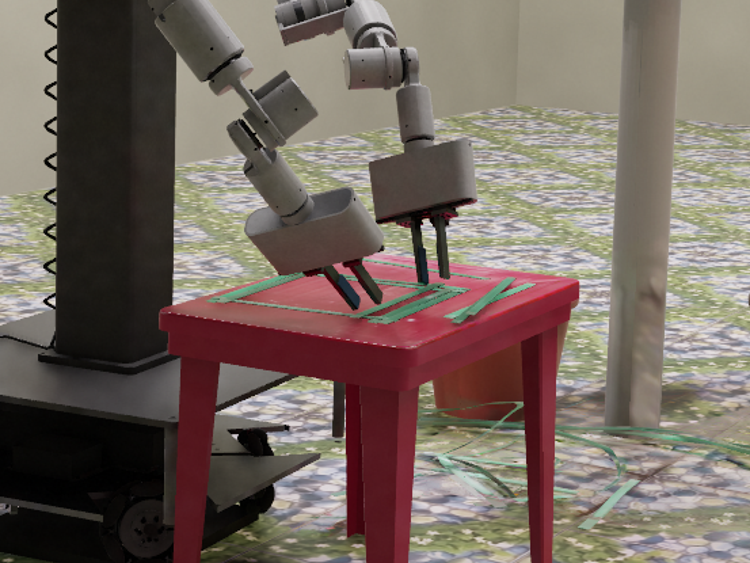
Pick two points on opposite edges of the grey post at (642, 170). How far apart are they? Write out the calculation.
True size ≈ 10.7 cm
Opposite edges: (615, 169), (672, 172)
Apparent size = √((672 − 615)² + (172 − 169)²) = 57 px
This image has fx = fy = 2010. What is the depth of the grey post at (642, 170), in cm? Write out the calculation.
Distance from the camera = focal length × true size / apparent size = 2010 × 10.7 / 57 = 377.3 cm
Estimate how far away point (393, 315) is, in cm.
271.9
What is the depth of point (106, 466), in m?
3.105
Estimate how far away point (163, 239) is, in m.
3.131
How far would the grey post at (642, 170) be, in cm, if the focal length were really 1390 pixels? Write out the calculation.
Distance from the camera = focal length × true size / apparent size = 1390 × 10.7 / 57 = 260.9 cm
